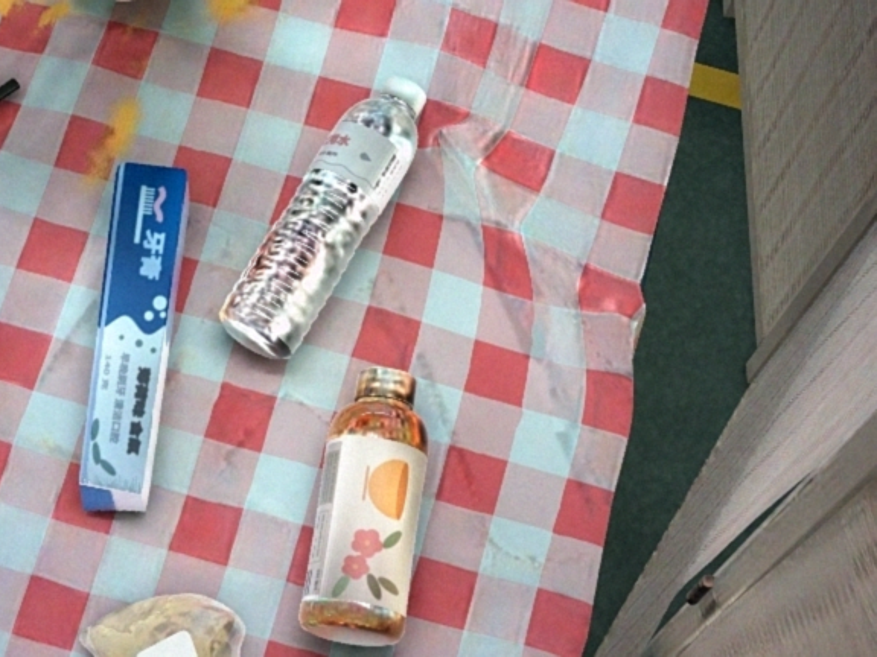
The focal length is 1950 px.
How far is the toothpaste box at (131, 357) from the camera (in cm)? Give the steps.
Physical size ≈ 23.1 cm
Endpoints: (113, 509), (155, 166)
Size in pixels = √((155 - 113)² + (509 - 166)²) = 346 px
Distance from the camera = focal length × physical size / size in pixels = 1950 × 23.1 / 346 = 130.2 cm
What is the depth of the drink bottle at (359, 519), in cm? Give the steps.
Physical size ≈ 6.3 cm
Endpoints: (316, 513), (417, 527)
Size in pixels = √((417 - 316)² + (527 - 513)²) = 102 px
Distance from the camera = focal length × physical size / size in pixels = 1950 × 6.3 / 102 = 120.4 cm
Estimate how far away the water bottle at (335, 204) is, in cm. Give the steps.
Physical size ≈ 19.8 cm
Endpoints: (246, 347), (401, 100)
Size in pixels = √((401 - 246)² + (347 - 100)²) = 292 px
Distance from the camera = focal length × physical size / size in pixels = 1950 × 19.8 / 292 = 132.2 cm
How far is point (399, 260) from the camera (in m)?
1.33
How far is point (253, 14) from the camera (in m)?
1.39
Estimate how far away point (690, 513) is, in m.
1.83
